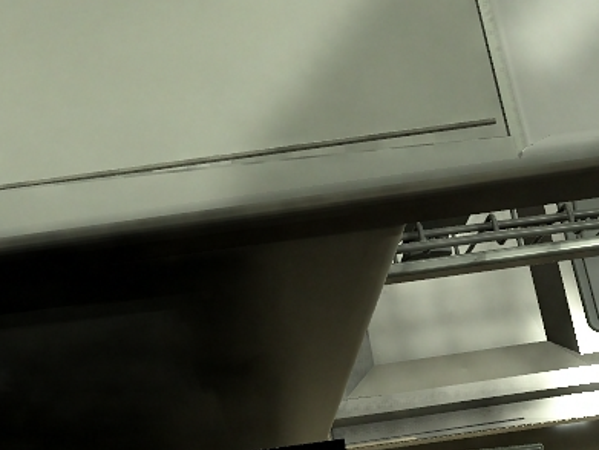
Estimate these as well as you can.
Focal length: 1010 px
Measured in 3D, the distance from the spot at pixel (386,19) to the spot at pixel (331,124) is 33 mm.
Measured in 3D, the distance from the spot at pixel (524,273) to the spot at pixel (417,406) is 168 mm.
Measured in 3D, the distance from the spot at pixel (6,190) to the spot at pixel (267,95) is 68 mm.
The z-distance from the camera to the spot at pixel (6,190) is 239 mm.
